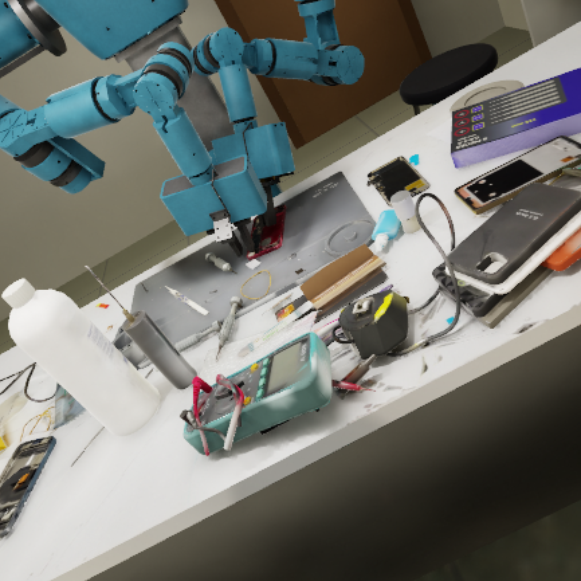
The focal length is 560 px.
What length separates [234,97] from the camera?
0.912m

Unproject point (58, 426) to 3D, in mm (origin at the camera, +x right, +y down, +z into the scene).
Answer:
(-339, 197, 826)

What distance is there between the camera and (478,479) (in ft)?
2.405

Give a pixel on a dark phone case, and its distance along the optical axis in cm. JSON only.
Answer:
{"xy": [510, 222], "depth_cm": 62.8}

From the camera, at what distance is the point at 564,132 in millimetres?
762

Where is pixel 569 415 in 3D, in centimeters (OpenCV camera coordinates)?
(34.2, 15.2, 69.9)

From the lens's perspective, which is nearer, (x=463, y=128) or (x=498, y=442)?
(x=498, y=442)

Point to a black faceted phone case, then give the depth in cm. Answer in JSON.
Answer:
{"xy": [475, 306], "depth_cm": 58.4}

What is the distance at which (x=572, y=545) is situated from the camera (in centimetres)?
110.3

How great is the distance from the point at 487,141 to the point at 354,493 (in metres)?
0.515

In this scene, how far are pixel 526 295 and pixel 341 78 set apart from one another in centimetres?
68.0

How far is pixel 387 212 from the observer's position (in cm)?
80.7

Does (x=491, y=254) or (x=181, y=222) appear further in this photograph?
(x=181, y=222)

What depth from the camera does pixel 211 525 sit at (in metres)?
0.689

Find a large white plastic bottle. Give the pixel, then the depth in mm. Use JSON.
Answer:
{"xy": [43, 337], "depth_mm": 642}

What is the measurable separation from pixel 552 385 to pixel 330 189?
0.493 m

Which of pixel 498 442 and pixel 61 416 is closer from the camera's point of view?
pixel 498 442

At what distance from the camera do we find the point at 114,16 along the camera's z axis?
1009 mm

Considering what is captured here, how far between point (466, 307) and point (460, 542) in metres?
0.388

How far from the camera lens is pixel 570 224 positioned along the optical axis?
59.8cm

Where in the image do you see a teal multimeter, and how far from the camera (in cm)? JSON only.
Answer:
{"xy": [295, 379], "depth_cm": 56.9}
